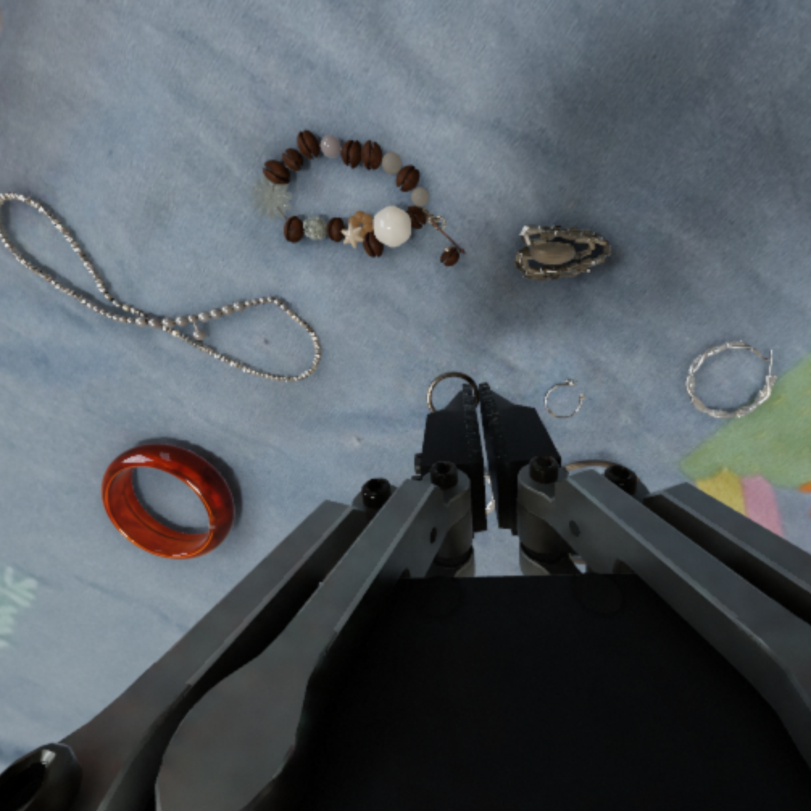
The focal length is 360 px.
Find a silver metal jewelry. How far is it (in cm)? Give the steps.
Location: (542, 252)
Endpoints: (517, 253), (611, 253)
Apparent size = 611 - 517 = 94 px
Actual size: about 4.3 cm
Distance from the camera = focal length * actual size / apparent size = 360 * 4.3 / 94 = 16.5 cm
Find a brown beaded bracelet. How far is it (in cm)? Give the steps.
Location: (276, 181)
Endpoints: (353, 244), (371, 143)
Apparent size = sqrt((371 - 353)^2 + (244 - 143)^2) = 103 px
Actual size: about 4.5 cm
Distance from the camera = focal length * actual size / apparent size = 360 * 4.5 / 103 = 15.7 cm
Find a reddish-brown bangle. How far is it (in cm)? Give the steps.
Location: (120, 503)
Endpoints: (106, 469), (230, 532)
Apparent size = sqrt((230 - 106)^2 + (532 - 469)^2) = 139 px
Actual size: about 7.5 cm
Distance from the camera = focal length * actual size / apparent size = 360 * 7.5 / 139 = 19.4 cm
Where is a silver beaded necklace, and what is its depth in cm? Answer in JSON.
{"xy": [142, 323], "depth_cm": 18.3}
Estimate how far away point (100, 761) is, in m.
0.029
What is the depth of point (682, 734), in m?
0.032
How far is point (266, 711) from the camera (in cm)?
3.1
